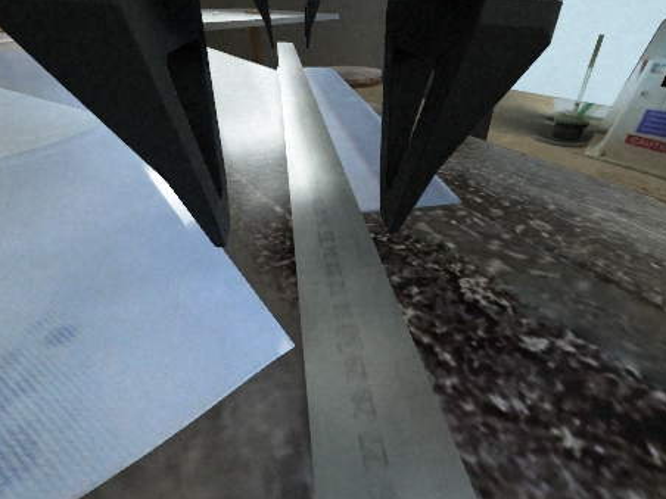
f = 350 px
Question: In this image, which is closer: the spot at (27,178) or the spot at (392,342)?
Answer: The spot at (392,342).

Question: With the spot at (155,387) as zero, what's the depth of the spot at (16,165)?
Answer: 10.6 centimeters.

Question: More than 4 centimeters between the camera and the spot at (149,383)? Write 1 for yes and 0 for no.
Answer: 1

